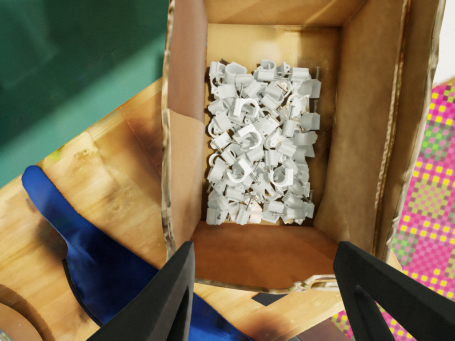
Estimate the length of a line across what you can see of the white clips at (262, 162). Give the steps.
Actual span ~ 16.8 cm
Edges: (261, 219), (265, 59)
Apparent span = sqrt((265 - 261)**2 + (219 - 59)**2) = 160 px
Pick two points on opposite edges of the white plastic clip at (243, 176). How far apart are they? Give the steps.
Actual span ~ 2.0 cm
Edges: (236, 182), (252, 170)
Apparent span = sqrt((252 - 236)**2 + (182 - 170)**2) = 20 px
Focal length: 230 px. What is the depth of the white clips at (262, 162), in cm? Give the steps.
Depth = focal length * actual span / apparent span = 230 * 16.8 / 160 = 24.1 cm
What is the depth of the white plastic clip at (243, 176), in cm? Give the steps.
Depth = focal length * actual span / apparent span = 230 * 2.0 / 20 = 23.0 cm
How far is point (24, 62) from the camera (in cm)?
37.5
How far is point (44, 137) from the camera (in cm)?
38.8
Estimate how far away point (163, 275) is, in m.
0.061
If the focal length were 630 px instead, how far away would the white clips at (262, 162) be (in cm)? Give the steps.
Depth = focal length * actual span / apparent span = 630 * 16.8 / 160 = 66.2 cm
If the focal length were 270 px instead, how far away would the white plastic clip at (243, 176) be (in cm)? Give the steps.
Depth = focal length * actual span / apparent span = 270 * 2.0 / 20 = 27.0 cm
